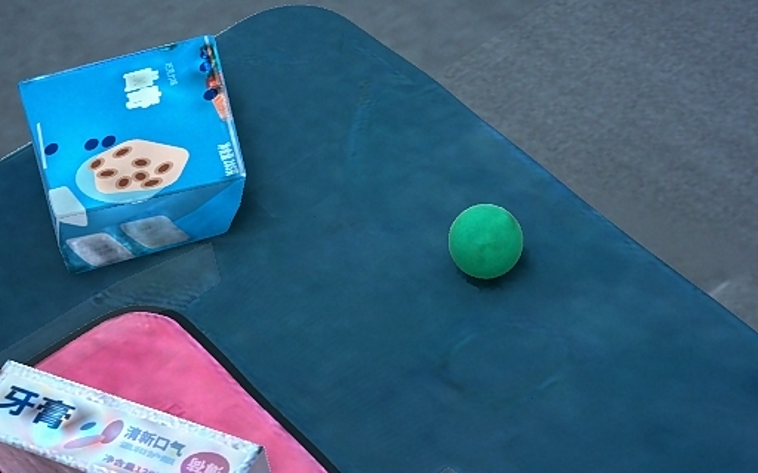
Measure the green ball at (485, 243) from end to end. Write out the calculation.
Actual size ≈ 5.1 cm
Opposite edges: (485, 203), (485, 279)
Apparent size = 279 − 203 = 76 px
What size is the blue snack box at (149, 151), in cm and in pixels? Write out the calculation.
Actual size ≈ 14.1 cm
Opposite edges: (41, 178), (235, 131)
Apparent size = √((235 − 41)² + (178 − 131)²) = 200 px
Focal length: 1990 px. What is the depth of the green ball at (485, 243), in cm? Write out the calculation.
Distance = focal length × actual size ÷ apparent size = 1990 × 5.1 ÷ 76 = 133.5 cm
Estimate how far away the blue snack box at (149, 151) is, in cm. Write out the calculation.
Distance = focal length × actual size ÷ apparent size = 1990 × 14.1 ÷ 200 = 140.3 cm
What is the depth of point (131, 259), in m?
1.419
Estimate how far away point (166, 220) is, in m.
1.399
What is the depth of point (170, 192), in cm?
138.7
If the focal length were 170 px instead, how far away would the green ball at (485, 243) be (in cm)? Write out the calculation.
Distance = focal length × actual size ÷ apparent size = 170 × 5.1 ÷ 76 = 11.4 cm
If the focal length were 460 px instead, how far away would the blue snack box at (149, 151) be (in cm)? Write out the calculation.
Distance = focal length × actual size ÷ apparent size = 460 × 14.1 ÷ 200 = 32.4 cm
